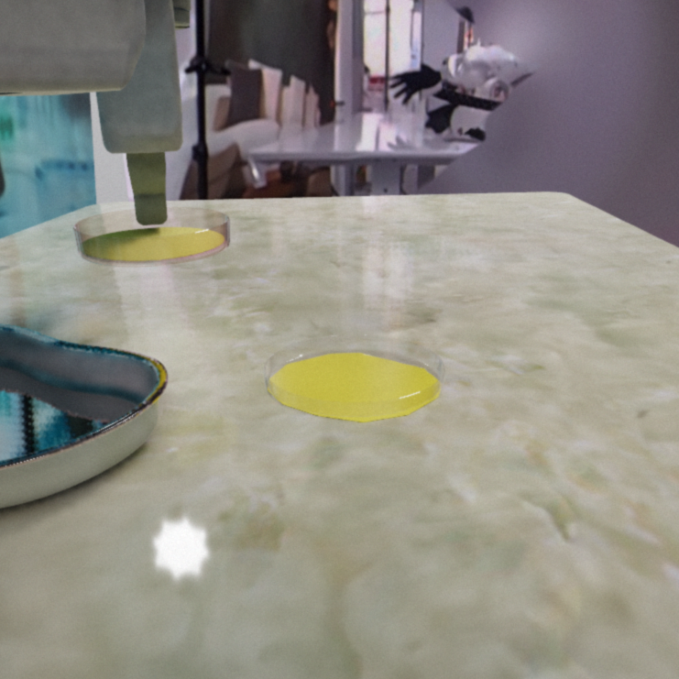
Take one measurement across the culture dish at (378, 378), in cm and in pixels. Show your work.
Real span ≈ 8.8 cm
Edge pixels: (264, 378), (445, 378)
Span in the image = 445 − 264 = 181 px
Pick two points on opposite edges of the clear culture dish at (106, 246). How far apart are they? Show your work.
Real span ≈ 7.9 cm
Edge pixels: (75, 241), (229, 233)
Span in the image = √((229 − 75)² + (241 − 233)²) = 154 px
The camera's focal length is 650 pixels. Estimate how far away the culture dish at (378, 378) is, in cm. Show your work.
Distance = focal length × real span ÷ span in the image = 650 × 8.8 ÷ 181 = 31.6 cm
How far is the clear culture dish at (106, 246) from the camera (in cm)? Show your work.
Distance = focal length × real span ÷ span in the image = 650 × 7.9 ÷ 154 = 33.3 cm
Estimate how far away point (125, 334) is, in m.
0.405
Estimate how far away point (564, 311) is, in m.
0.414
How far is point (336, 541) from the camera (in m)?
0.207
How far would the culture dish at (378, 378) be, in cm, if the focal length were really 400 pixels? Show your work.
Distance = focal length × real span ÷ span in the image = 400 × 8.8 ÷ 181 = 19.4 cm
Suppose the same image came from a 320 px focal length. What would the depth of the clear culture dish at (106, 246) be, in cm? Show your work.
Distance = focal length × real span ÷ span in the image = 320 × 7.9 ÷ 154 = 16.4 cm
